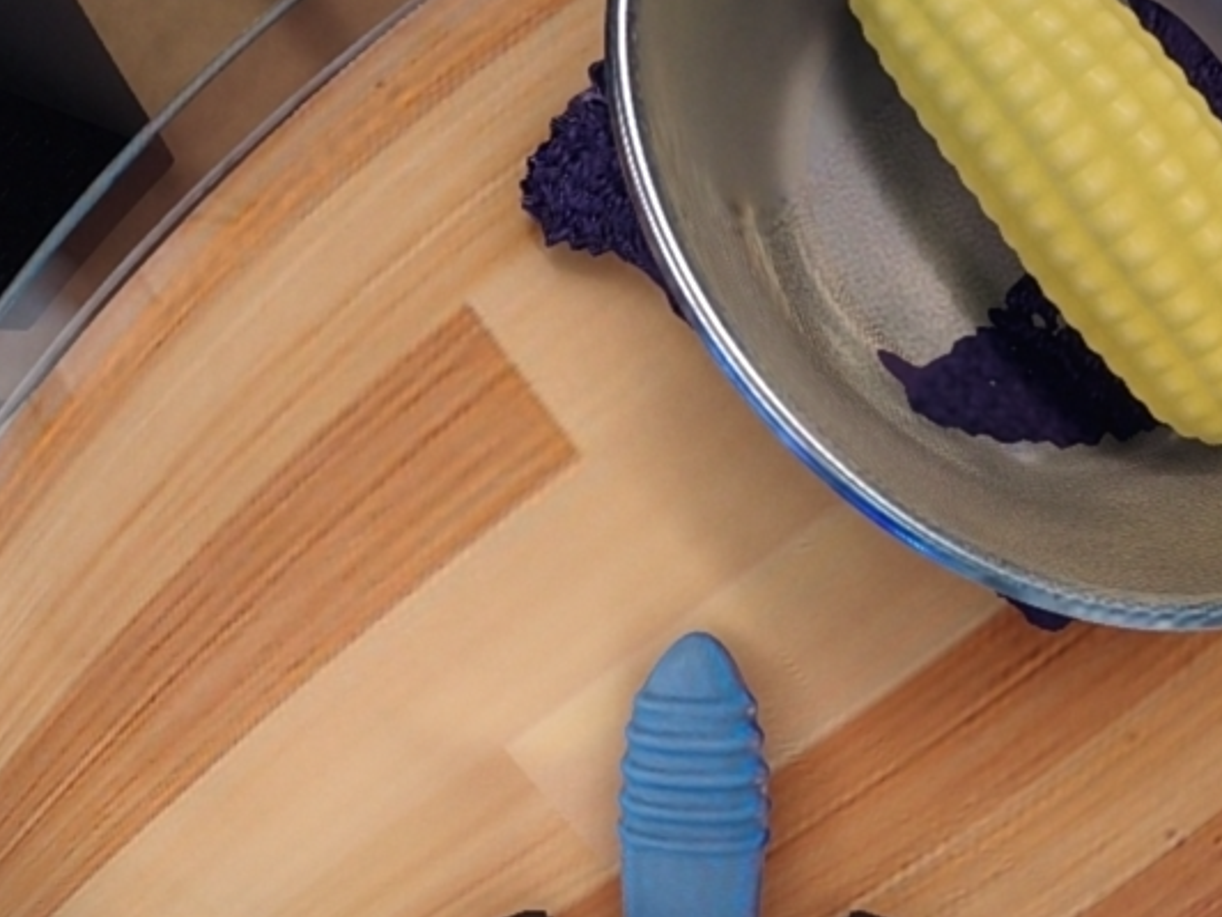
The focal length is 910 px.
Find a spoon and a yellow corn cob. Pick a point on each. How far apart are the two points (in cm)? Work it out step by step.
Spoon: at (671, 787), depth ≈ 13.3 cm
Yellow corn cob: at (1204, 345), depth ≈ 9.7 cm
Gap in the image plane ≈ 8.8 cm
Depth gap = 13.3 − 9.7 = 3.6 cm
Distance = √(gap in the image plane² + depth gap²) = √(8.8² + 3.6²) = 9.5 cm
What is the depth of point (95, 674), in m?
0.143
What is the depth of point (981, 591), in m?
0.141
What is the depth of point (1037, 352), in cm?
12.4
